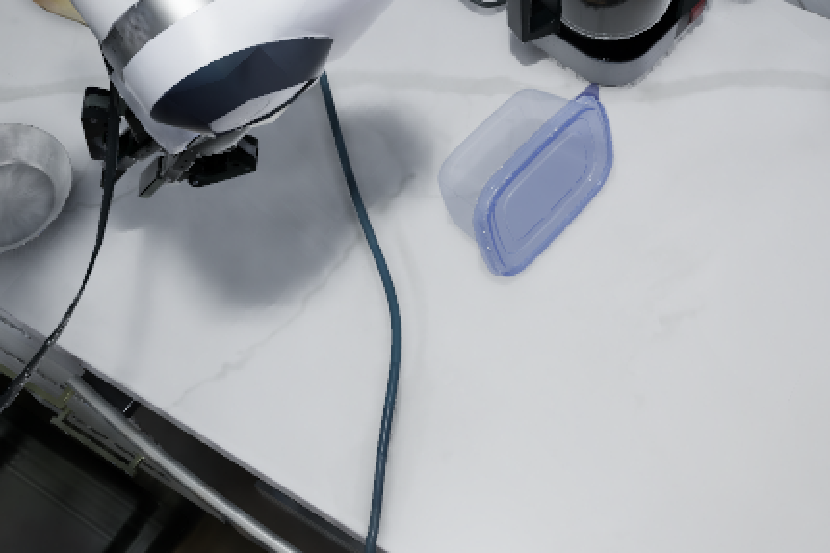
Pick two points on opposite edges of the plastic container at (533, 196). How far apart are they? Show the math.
Actual span ≈ 15.8 cm
Opposite edges: (479, 251), (610, 120)
Apparent span = √((610 - 479)² + (251 - 120)²) = 185 px
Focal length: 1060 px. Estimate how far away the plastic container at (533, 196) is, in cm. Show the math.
Distance from the camera = focal length × actual span / apparent span = 1060 × 15.8 / 185 = 90.5 cm
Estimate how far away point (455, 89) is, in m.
0.999
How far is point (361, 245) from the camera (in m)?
0.913
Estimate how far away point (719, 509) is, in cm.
79.5
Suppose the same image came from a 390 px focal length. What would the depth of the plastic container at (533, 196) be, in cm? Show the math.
Distance from the camera = focal length × actual span / apparent span = 390 × 15.8 / 185 = 33.3 cm
